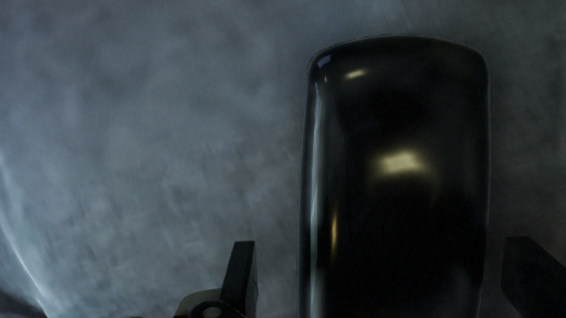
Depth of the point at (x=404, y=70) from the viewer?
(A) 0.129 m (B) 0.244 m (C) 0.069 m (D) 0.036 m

A

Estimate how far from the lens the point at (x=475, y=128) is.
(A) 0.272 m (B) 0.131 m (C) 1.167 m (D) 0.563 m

B

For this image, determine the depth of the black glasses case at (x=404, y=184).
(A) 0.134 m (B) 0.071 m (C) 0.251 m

A

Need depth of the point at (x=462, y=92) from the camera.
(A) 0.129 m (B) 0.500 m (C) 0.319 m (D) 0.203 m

A

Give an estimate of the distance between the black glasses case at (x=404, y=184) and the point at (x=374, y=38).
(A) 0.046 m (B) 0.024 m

A

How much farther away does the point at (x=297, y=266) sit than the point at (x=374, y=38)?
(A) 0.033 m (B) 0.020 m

B

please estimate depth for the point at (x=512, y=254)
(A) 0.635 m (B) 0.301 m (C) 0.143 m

C

